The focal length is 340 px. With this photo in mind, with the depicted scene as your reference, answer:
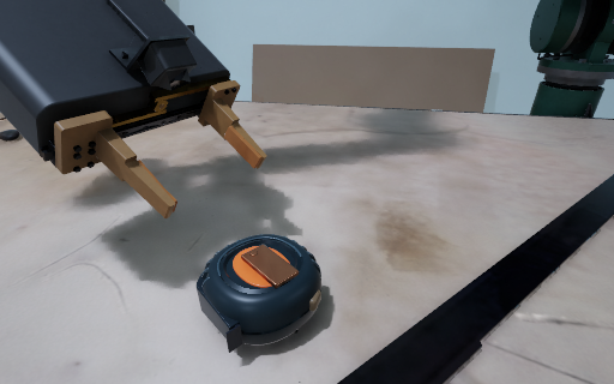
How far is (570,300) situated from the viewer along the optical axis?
0.228 metres

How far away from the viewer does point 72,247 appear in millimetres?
278

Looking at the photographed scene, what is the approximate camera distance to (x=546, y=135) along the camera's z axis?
522 mm

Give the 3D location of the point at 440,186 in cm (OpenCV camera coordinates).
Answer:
(14.8, -0.6, 37.2)

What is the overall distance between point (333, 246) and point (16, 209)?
0.313m

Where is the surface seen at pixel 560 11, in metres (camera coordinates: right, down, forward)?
(0.410, -0.292, 0.544)

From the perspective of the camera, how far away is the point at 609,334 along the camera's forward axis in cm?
20.4

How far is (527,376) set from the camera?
181 millimetres

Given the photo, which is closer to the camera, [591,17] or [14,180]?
[14,180]

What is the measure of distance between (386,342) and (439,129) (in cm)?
43.1

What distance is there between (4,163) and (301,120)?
1.367 feet

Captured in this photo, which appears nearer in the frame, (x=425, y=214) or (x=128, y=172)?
(x=128, y=172)

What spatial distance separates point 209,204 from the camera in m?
0.338

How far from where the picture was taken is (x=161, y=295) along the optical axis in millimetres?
231

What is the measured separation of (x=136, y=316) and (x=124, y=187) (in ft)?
0.647

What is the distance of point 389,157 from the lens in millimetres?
443

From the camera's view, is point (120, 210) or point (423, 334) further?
point (120, 210)
